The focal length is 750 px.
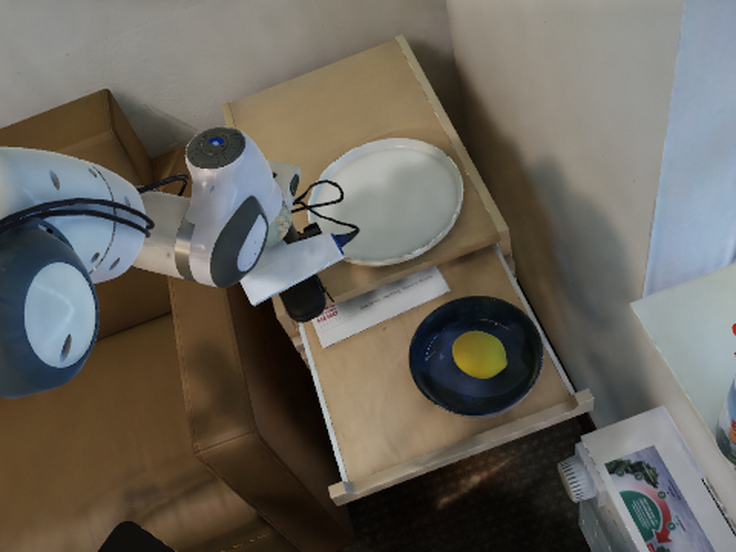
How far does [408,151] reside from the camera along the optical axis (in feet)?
4.312

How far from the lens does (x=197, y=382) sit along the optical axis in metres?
1.199

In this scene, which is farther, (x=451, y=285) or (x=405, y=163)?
(x=405, y=163)

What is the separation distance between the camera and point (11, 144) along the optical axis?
1403 millimetres

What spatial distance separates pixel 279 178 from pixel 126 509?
0.755m

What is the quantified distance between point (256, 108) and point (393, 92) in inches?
10.90

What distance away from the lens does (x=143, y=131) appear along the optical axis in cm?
154.1

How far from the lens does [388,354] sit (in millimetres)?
1147

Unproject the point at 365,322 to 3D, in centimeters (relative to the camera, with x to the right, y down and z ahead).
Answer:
(-0.4, 7.4, 118.5)

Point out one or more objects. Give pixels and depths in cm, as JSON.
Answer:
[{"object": "white leaflet", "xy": [419, 290], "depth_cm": 119.6}, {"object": "yellow lemon", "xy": [480, 358], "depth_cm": 103.2}]

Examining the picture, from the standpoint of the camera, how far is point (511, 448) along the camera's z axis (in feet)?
5.707

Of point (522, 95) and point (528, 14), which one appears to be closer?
point (528, 14)

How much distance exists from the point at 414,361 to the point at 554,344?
0.752 m

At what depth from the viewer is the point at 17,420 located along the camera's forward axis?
5.131 ft

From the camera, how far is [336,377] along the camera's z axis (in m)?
1.145

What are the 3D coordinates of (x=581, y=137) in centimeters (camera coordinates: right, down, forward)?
(29.0, -18.8, 101.3)

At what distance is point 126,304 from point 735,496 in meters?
1.195

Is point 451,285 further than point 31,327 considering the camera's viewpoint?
Yes
